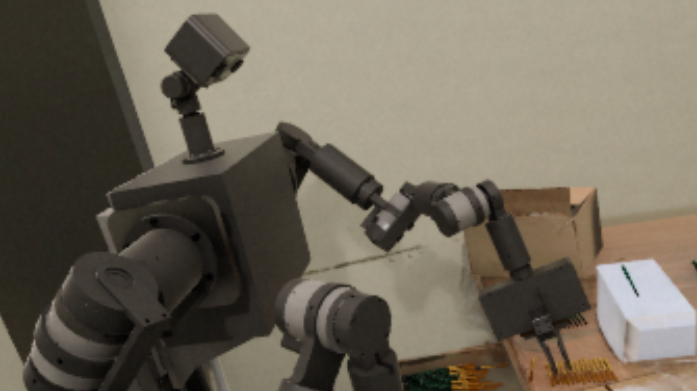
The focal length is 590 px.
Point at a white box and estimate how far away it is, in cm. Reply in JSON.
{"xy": [637, 337], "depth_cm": 98.7}
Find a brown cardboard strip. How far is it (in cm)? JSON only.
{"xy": [685, 387], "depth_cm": 91.0}
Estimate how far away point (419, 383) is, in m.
1.39
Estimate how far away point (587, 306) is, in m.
0.93
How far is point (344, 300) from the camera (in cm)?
51.6
